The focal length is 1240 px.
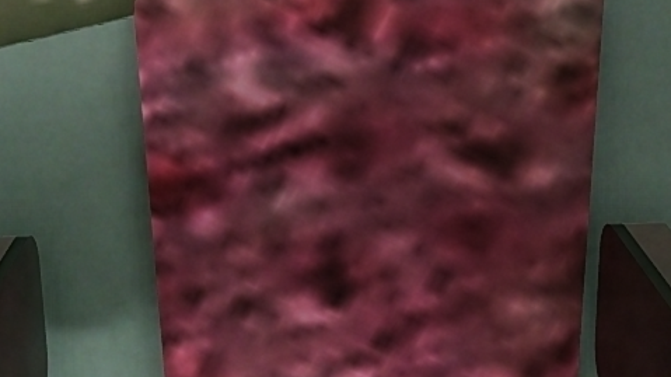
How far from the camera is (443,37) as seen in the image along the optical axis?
0.157 metres

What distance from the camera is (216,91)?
15.8cm

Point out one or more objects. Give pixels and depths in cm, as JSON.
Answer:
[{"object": "pink mottled square", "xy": [348, 356], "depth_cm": 17.0}]

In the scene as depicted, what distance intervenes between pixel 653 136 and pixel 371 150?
0.037m

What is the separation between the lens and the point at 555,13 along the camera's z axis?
15.6 cm

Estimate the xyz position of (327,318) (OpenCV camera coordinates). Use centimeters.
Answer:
(-0.1, 1.8, 16.8)

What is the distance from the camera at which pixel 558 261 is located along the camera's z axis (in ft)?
0.548

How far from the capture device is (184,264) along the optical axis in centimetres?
16.5

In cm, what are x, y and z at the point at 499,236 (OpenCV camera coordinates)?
(2.2, 0.6, 16.6)

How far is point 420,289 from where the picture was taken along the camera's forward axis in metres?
0.168

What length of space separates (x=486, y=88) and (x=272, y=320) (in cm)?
4.2

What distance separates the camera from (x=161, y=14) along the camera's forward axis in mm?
154

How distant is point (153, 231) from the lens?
16.4 cm
